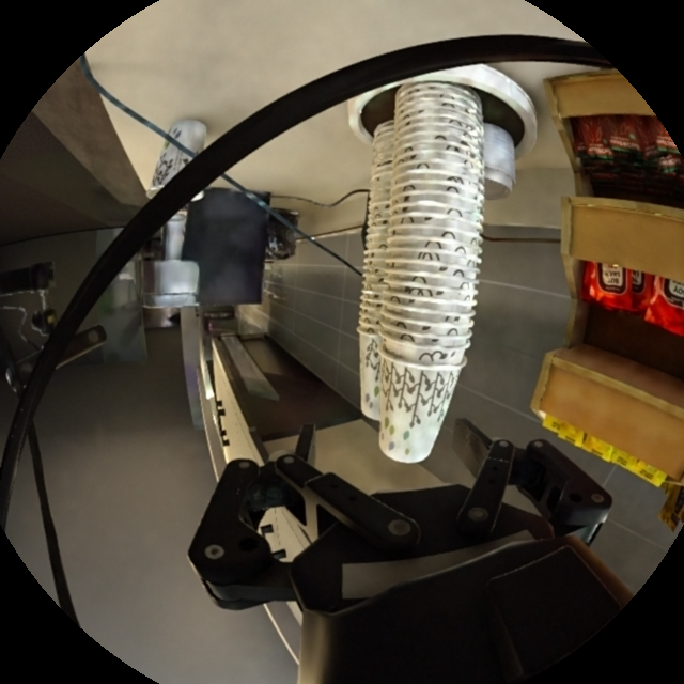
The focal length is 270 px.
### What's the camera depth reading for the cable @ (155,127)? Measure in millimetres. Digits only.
157

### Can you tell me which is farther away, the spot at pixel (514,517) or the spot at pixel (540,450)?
spot at pixel (540,450)

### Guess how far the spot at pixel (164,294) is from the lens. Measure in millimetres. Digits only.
599

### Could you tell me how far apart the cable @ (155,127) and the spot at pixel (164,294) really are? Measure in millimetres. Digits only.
536

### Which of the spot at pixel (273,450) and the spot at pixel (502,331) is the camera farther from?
spot at pixel (273,450)

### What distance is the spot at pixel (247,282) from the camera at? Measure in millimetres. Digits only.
701

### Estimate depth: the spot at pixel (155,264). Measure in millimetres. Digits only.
559

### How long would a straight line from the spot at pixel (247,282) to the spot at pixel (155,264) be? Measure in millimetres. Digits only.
267

